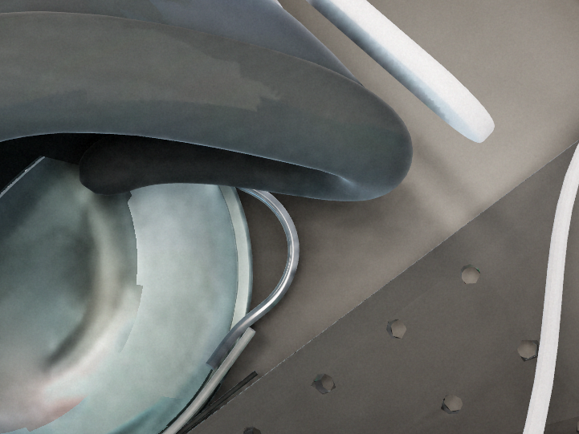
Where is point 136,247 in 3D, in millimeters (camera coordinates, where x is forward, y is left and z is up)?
(276, 39, -8)

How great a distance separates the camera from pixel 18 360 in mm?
275

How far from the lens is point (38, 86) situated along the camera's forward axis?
0.18m

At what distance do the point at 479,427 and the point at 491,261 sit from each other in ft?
0.15

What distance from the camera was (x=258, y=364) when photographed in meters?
0.32

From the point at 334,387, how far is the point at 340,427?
11 mm

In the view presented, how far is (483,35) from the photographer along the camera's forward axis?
31.6 centimetres

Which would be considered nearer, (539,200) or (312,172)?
(312,172)

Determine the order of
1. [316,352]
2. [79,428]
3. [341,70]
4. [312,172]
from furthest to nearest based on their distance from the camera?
[316,352]
[79,428]
[312,172]
[341,70]

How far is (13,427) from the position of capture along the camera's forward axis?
10.89 inches

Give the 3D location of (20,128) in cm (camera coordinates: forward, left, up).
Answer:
(18.3, 4.6, 1.5)

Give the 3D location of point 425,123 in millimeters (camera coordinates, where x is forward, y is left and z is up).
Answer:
(317, -40, 28)

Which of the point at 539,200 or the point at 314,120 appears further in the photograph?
the point at 539,200

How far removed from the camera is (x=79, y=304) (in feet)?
0.90

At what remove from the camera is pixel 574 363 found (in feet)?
0.95

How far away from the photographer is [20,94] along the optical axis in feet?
0.58

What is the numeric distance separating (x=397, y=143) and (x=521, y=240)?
105 mm

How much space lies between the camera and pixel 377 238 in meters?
0.32

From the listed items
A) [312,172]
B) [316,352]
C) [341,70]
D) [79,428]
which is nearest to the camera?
[341,70]

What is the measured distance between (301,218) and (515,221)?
6.3 cm

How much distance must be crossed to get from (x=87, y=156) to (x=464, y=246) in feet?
0.35

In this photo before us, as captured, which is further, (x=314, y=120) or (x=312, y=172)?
(x=312, y=172)

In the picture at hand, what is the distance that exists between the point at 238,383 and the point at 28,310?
6.4 centimetres
